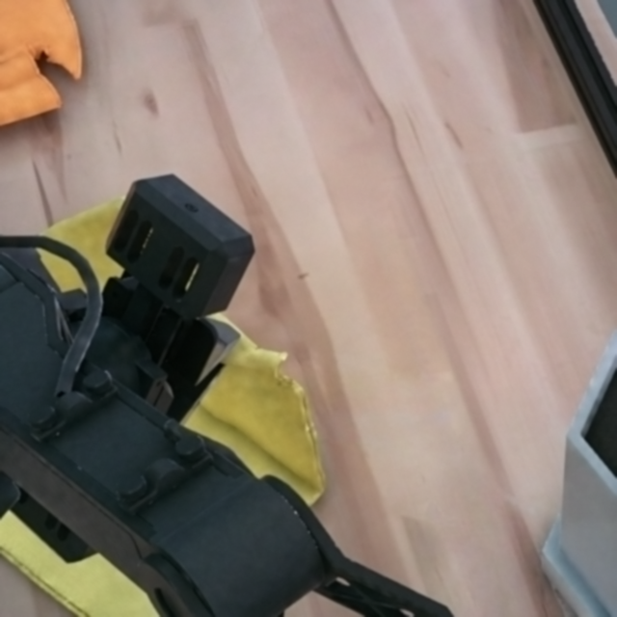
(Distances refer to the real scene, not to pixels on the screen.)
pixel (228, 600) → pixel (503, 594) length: 477 mm
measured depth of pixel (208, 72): 1197 mm
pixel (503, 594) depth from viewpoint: 981 mm
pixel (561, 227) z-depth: 1130 mm
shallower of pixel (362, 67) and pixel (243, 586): pixel (243, 586)
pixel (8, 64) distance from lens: 1169 mm
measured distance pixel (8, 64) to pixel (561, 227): 370 mm
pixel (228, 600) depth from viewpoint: 527 mm
